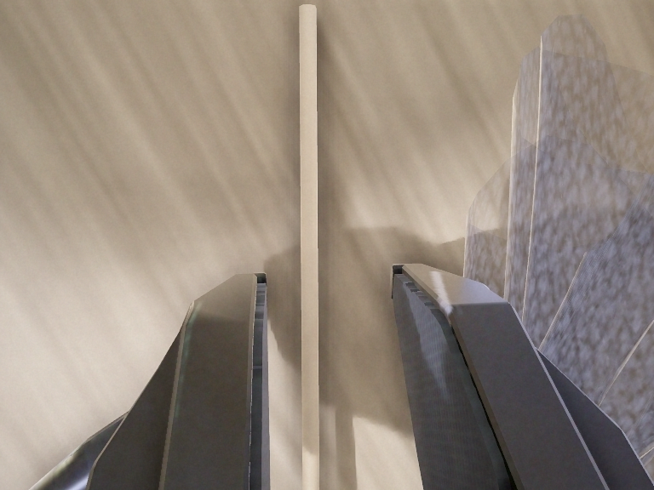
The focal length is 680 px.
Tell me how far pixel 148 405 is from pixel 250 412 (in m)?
0.015

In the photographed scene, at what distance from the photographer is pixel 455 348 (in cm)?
6.9

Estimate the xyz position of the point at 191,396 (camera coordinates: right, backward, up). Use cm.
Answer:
(-1.2, -6.2, -1.4)

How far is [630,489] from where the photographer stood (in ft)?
0.197

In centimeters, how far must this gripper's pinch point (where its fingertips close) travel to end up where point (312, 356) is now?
1.1

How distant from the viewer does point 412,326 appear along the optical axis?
8.8 cm

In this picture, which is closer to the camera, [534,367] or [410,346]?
[534,367]

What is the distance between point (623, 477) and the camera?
0.201 ft

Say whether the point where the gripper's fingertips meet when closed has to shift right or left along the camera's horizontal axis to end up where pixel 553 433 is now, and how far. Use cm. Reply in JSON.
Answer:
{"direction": "right", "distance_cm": 1.8}

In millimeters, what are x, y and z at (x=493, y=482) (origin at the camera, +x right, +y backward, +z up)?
(14, -56, -20)

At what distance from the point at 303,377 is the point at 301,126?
0.037 metres

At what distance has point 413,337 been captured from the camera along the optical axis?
88mm

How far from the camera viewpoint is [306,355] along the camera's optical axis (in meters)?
0.101

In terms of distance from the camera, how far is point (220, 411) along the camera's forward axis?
0.061 m

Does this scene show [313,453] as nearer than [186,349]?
No

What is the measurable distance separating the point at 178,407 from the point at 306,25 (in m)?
0.062

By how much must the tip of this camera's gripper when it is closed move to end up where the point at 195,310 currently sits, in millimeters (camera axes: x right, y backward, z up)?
(-16, 27, -1)

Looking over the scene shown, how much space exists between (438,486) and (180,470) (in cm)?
3.4

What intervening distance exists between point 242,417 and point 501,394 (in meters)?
0.023

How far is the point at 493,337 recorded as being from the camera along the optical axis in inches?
2.70

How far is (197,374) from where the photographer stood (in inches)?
2.55

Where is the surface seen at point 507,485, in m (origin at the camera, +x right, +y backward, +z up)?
(0.015, -0.054, -0.019)
